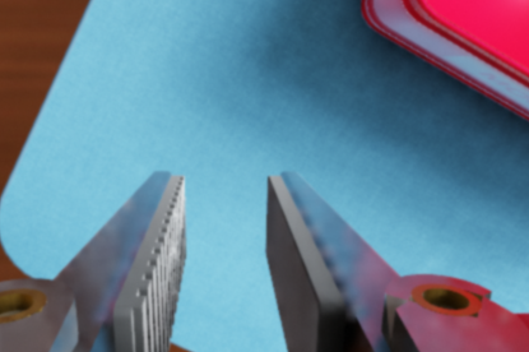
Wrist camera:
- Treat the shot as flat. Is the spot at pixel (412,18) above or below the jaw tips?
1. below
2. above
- 2
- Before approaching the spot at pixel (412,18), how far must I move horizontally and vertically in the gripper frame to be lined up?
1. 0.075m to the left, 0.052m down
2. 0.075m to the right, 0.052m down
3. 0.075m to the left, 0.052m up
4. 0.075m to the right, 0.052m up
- 4
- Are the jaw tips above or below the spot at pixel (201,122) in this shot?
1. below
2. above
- 1
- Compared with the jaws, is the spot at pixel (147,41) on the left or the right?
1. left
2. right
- 1
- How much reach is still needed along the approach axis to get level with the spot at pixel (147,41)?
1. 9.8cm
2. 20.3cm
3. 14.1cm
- 3
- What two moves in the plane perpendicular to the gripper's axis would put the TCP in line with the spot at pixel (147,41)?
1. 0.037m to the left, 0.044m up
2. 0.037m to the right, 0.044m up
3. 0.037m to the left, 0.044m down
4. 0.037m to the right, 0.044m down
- 1
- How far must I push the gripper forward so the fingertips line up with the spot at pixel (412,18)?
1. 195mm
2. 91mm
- 2
